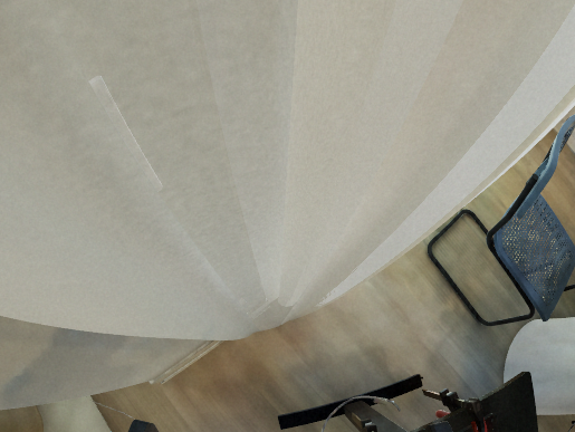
closer to camera: the spot at pixel (x=505, y=352) or the chair at (x=533, y=298)? Answer in a sentence.
Of the spot at pixel (x=505, y=352) and the chair at (x=533, y=298), the one in front from the camera's view is the chair at (x=533, y=298).
Give me the range from the camera to the spot at pixel (x=553, y=358). Answer in a sentence.
The spot at pixel (x=553, y=358) appears at a camera distance of 86.1 cm.
Checking: how far is the spot at pixel (x=200, y=420) from my camera right now? Answer in a sentence.
From the viewpoint of this photo, the spot at pixel (x=200, y=420) is 105.7 cm away.
